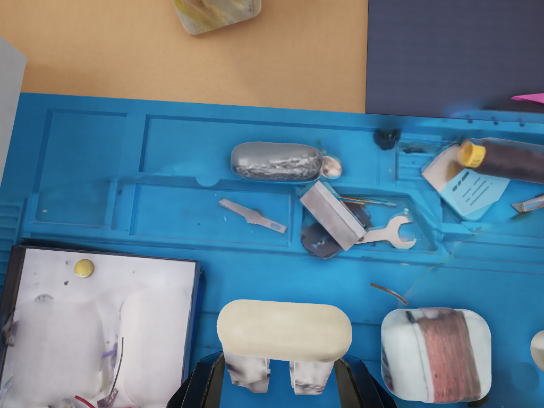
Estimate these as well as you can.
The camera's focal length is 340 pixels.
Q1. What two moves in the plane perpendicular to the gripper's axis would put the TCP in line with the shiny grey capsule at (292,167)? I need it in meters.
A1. The gripper should go 0.008 m to the right and 0.093 m up.

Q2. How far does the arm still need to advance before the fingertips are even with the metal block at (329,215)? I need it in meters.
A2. Still 0.026 m.

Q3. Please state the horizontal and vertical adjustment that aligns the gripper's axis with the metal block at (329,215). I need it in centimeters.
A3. To line the gripper up with the metal block at (329,215) in its own frame, it should move 2.8 cm to the right and 6.7 cm up.

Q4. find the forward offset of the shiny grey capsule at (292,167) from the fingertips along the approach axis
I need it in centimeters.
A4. About 2.7 cm, forward only.

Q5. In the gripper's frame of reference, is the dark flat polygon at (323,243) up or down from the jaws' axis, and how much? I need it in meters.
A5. The up/down move of the end effector in its own frame that lines it up with the dark flat polygon at (323,243) is 0.051 m up.

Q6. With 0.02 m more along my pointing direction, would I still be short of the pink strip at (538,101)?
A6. Yes

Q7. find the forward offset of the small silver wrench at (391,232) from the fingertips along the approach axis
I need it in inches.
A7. 1.2 in more.

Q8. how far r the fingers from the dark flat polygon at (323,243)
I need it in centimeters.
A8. Estimated at 6.3 cm.

